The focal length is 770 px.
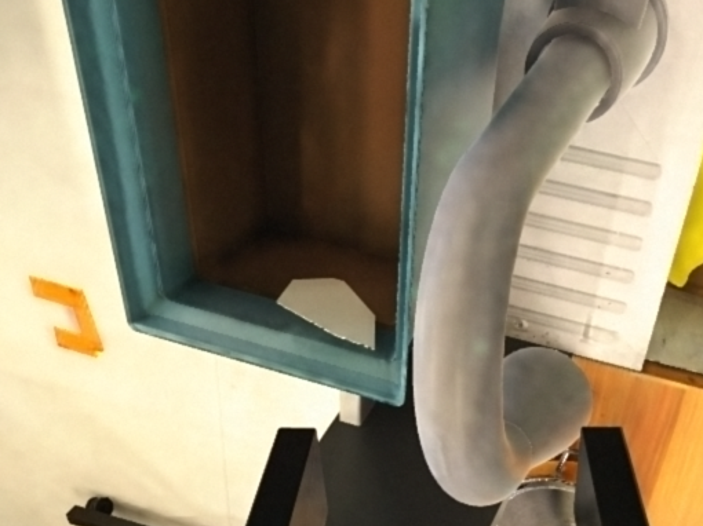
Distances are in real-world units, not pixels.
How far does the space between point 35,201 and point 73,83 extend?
25.1 cm

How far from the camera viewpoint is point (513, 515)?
1.388 feet

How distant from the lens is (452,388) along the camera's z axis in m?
0.16

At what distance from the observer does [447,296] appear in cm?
15.8

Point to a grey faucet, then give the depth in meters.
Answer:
[455,354], 0.157 meters

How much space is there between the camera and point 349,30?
10.02 inches

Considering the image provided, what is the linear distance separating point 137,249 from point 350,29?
97 millimetres

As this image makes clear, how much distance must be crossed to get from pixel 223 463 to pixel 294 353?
1.33 m

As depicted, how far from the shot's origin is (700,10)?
298mm

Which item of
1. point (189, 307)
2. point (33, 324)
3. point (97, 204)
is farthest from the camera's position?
point (33, 324)

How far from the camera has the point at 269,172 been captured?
0.29 m

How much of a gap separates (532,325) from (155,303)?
0.669 feet

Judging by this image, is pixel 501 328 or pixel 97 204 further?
pixel 97 204

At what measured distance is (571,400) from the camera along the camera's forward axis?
0.23 m

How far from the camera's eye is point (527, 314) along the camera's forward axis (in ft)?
1.30

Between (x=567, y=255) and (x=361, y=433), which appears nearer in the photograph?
(x=361, y=433)

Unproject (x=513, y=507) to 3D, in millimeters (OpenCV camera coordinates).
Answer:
(92, 140, 420)

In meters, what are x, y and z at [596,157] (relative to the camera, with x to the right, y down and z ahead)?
(0.111, -0.048, 0.343)
